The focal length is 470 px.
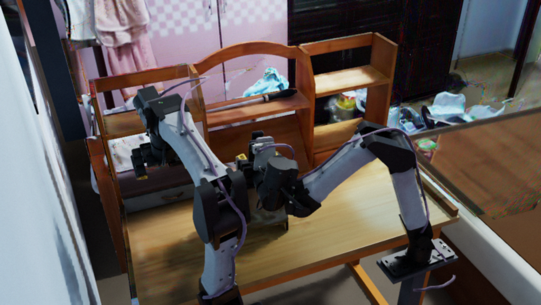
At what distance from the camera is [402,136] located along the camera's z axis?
109.1 cm

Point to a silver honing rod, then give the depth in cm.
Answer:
[291,92], 154.2 cm

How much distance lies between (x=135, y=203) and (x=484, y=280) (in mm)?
1331

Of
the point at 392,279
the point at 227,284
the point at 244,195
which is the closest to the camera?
the point at 244,195

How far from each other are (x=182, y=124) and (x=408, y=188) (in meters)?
0.556

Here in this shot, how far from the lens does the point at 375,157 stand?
1.055 m

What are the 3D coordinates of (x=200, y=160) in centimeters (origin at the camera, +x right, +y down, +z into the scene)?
(-12.7, 1.5, 85.9)

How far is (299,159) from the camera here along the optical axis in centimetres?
165.1

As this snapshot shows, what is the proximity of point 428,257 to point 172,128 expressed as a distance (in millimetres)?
773

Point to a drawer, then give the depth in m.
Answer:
[175,192], 1.512 m

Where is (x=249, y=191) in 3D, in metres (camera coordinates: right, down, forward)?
(-0.060, 0.108, 1.315)

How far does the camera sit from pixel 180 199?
153.6 centimetres

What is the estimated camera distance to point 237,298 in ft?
3.556

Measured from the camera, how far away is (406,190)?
112.2 centimetres

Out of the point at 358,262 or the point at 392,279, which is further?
the point at 358,262

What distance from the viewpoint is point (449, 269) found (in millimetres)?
2023

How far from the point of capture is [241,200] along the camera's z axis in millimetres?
860

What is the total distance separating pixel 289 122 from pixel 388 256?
1.944 feet

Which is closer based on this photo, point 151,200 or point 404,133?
point 404,133
